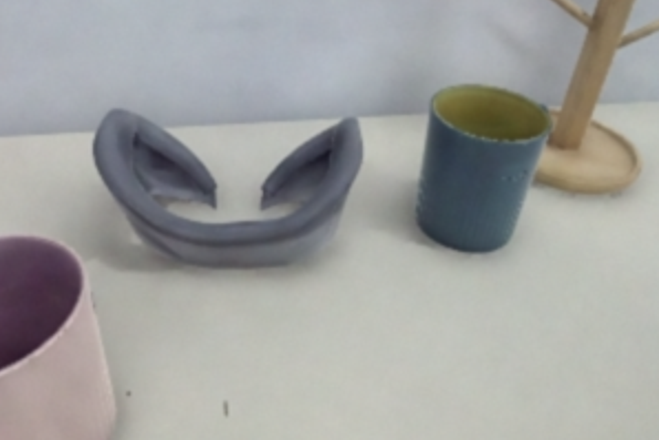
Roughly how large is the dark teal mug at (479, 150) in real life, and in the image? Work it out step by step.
Actual span ≈ 12.2 cm
Endpoints: (447, 247), (500, 88)
Span in the image = √((500 − 447)² + (247 − 88)²) = 168 px
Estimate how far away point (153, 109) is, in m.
0.51
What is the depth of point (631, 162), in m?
0.50
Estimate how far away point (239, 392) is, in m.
0.30
